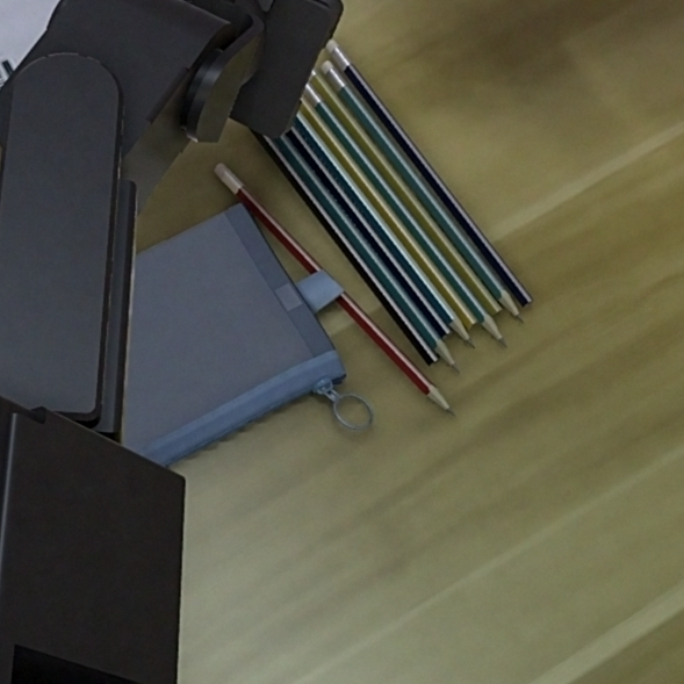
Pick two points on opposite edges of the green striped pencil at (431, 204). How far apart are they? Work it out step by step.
Real span ≈ 18.5 cm
Opposite edges: (322, 62), (522, 322)
Apparent span = sqrt((522 - 322)^2 + (322 - 62)^2) = 328 px
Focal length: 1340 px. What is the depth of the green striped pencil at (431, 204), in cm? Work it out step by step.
Distance from the camera = focal length * real span / apparent span = 1340 * 18.5 / 328 = 75.6 cm
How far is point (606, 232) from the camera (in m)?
0.727
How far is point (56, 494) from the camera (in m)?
0.411
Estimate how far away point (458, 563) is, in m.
0.669
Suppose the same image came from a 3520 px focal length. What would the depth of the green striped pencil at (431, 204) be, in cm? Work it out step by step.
Distance from the camera = focal length * real span / apparent span = 3520 * 18.5 / 328 = 198.5 cm
